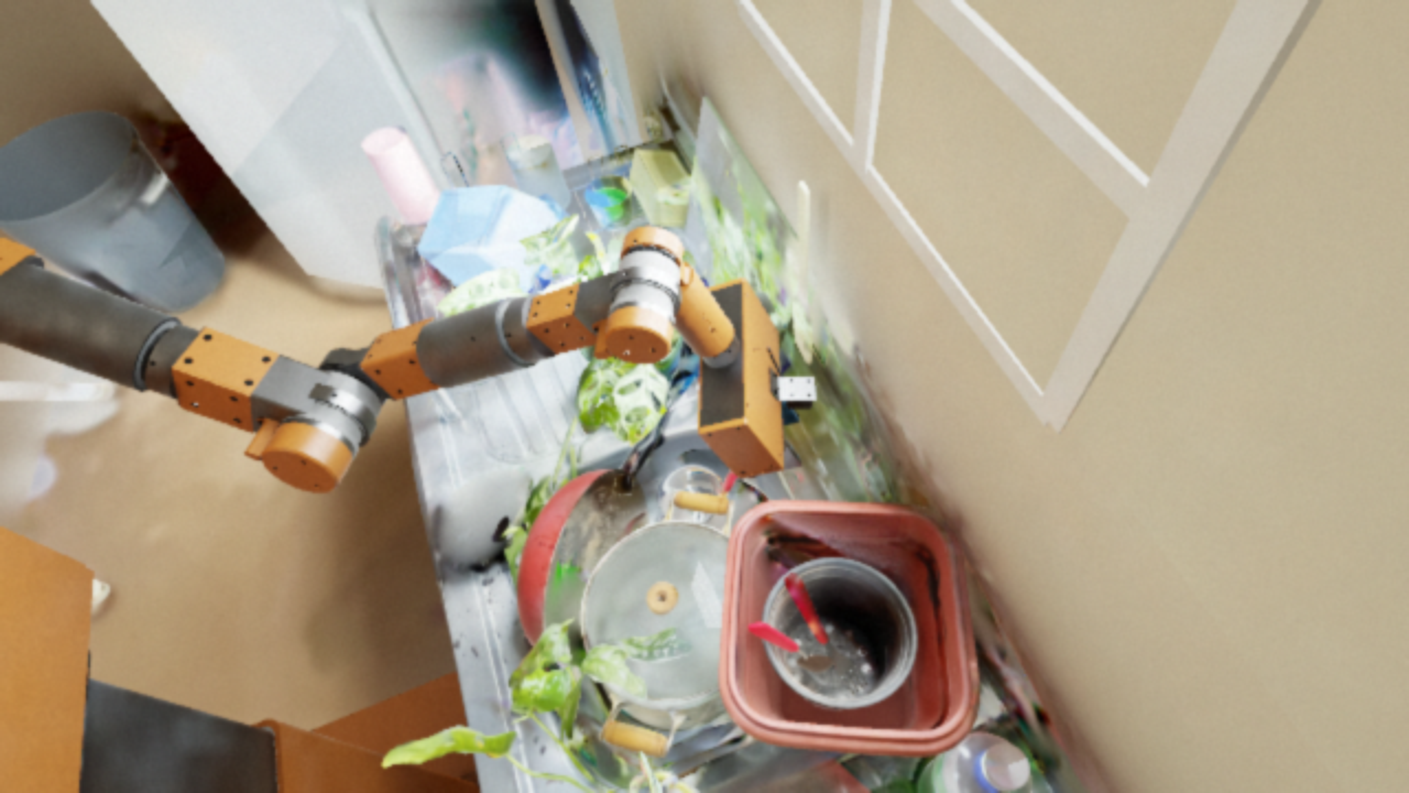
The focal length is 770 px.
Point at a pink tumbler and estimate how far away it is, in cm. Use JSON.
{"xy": [399, 150], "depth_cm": 115.0}
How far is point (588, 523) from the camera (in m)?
1.044
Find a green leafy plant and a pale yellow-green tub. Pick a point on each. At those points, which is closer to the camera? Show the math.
Green leafy plant: at (551, 688), depth ≈ 77.1 cm
Pale yellow-green tub: at (670, 190), depth ≈ 117.7 cm
Compare the depths: 77.1 < 117.7
Closer: green leafy plant
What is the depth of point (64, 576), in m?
0.620
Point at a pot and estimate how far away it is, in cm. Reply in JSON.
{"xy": [615, 734], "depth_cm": 85.0}
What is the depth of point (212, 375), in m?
0.615
